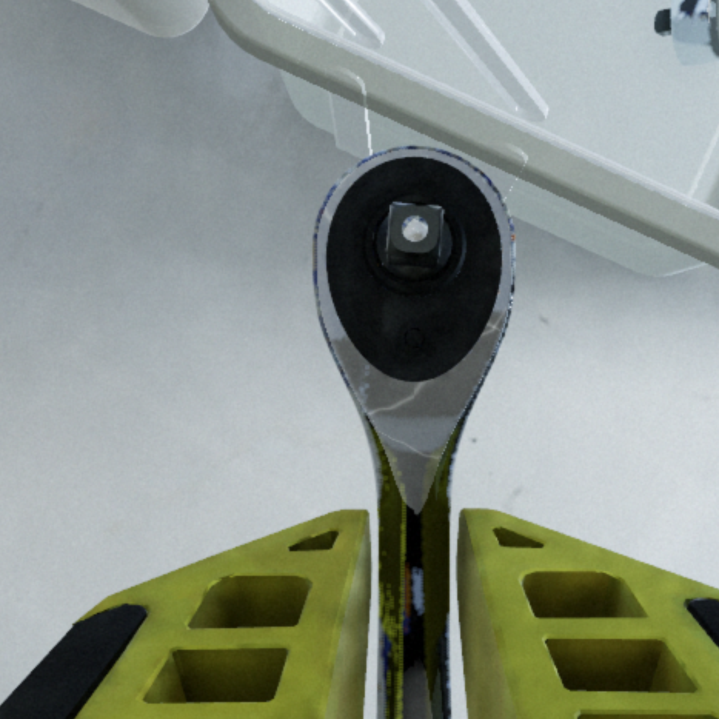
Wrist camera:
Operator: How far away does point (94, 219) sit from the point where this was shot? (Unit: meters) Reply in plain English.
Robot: Point (94, 219) lies at roughly 0.227 meters from the camera.
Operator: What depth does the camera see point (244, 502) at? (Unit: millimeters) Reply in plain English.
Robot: Point (244, 502) lies at roughly 222 millimeters from the camera.
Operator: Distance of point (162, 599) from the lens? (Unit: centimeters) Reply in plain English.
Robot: Point (162, 599) sits 7.0 centimeters from the camera.
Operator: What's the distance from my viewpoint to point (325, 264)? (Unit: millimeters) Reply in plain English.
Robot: Looking through the camera, point (325, 264) is about 89 millimeters away.
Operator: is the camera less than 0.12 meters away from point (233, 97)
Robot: No.
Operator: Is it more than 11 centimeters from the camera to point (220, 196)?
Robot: Yes.
